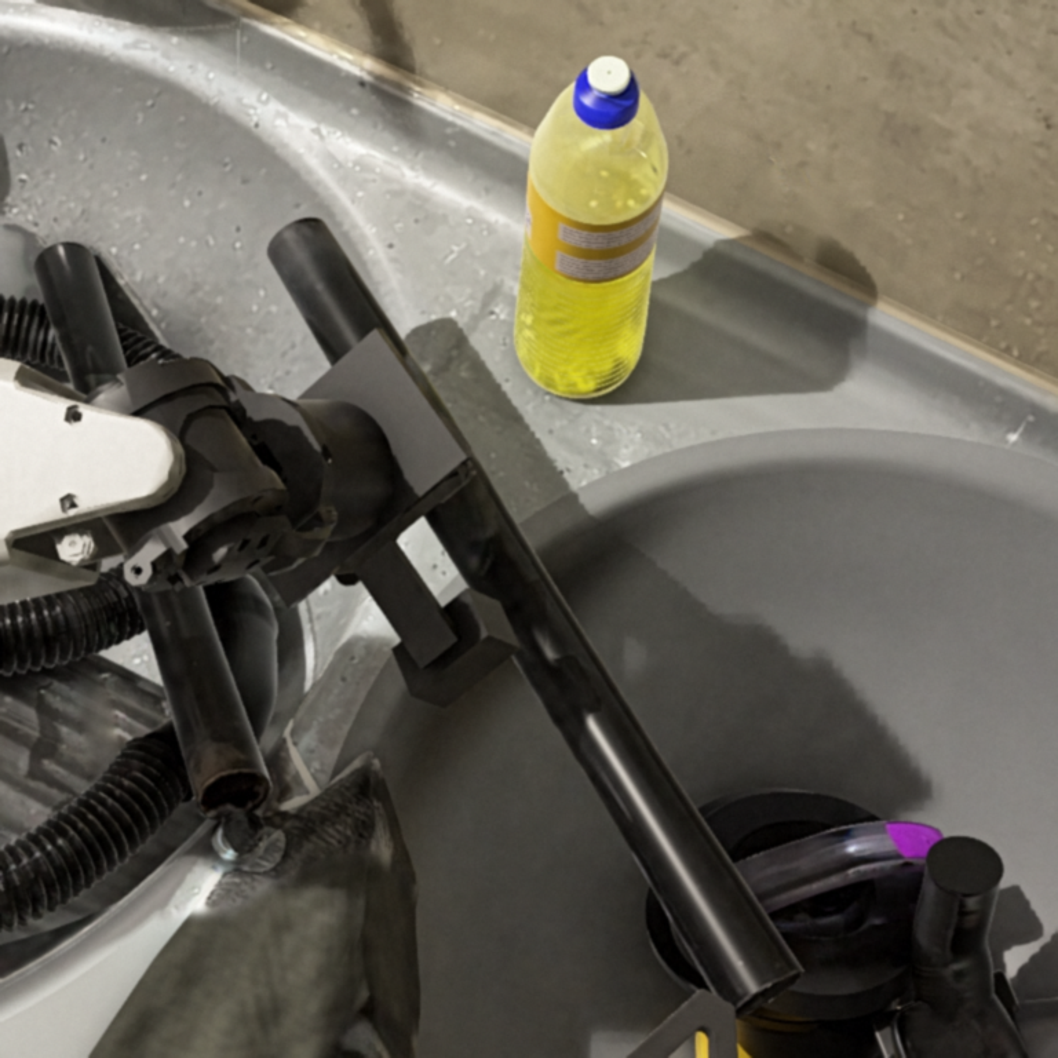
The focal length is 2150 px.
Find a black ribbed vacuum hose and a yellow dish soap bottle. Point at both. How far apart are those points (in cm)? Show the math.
Black ribbed vacuum hose: pixel (134, 805), depth ≈ 98.7 cm
Yellow dish soap bottle: pixel (606, 204), depth ≈ 93.0 cm
Difference in the image plane ≈ 34.4 cm
Depth difference = 98.7 - 93.0 = 5.7 cm
Distance = √(difference in the image plane² + depth difference²) = √(34.4² + 5.7²) = 34.9 cm
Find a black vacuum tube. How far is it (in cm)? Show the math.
Location: (555, 656)
Opposite edges: (573, 756), (636, 716)
Span in pixels = √((636 - 573)² + (756 - 716)²) = 75 px
Real span ≈ 3.1 cm
Distance = focal length × real span / span in pixels = 2150 × 3.1 / 75 = 88.9 cm
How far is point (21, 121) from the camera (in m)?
1.22
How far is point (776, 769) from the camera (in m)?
1.20
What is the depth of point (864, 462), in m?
1.09
